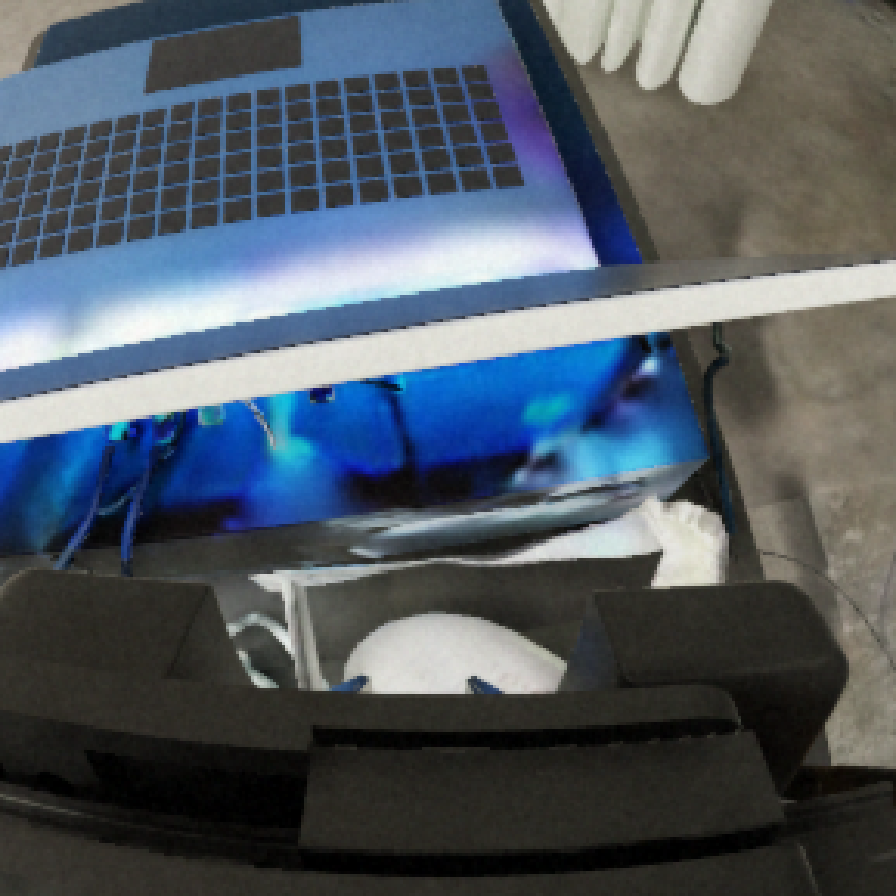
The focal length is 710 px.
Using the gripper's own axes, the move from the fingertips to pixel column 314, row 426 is 2.2 in left, 1.4 in down and 7.7 in forward.
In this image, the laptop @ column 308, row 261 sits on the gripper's left.
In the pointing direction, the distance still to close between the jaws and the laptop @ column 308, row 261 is 9.5 in.
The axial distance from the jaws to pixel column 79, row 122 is 13.3 in.
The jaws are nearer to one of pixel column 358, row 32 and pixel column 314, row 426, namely pixel column 314, row 426.
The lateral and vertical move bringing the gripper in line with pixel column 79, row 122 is 9.2 in left and 4.5 in up.
